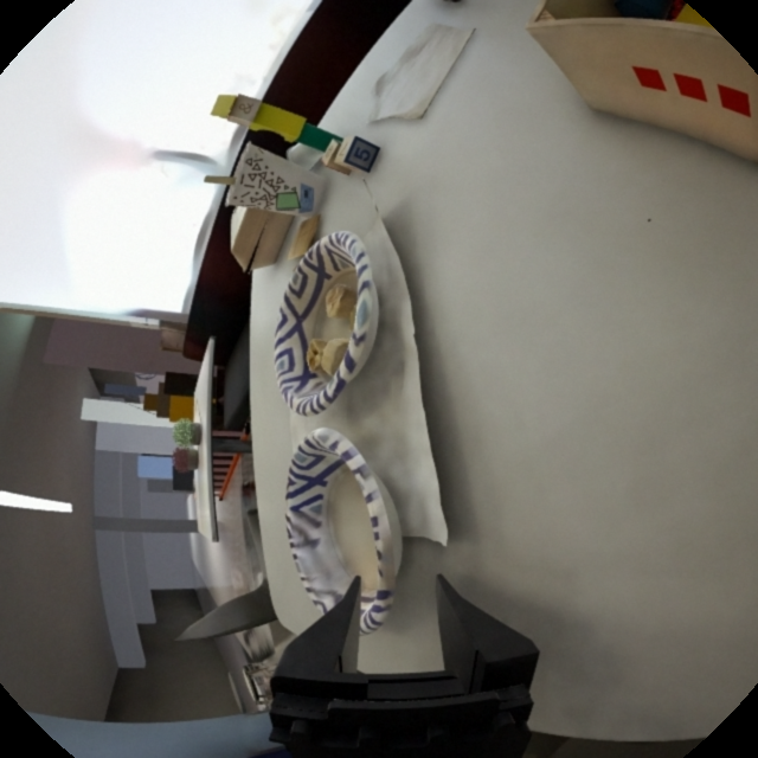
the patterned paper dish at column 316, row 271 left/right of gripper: left
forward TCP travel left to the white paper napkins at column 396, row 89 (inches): 2
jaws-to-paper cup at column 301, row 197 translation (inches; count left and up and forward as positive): [+4, +14, +7]
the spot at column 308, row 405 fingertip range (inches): 6
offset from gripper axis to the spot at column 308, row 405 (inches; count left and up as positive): [+2, +4]
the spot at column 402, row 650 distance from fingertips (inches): 4
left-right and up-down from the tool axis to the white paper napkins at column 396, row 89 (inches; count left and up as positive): [+0, +17]
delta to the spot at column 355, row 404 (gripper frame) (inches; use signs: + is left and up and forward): [+1, +4, +4]
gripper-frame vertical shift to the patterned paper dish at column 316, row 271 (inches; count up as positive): +9
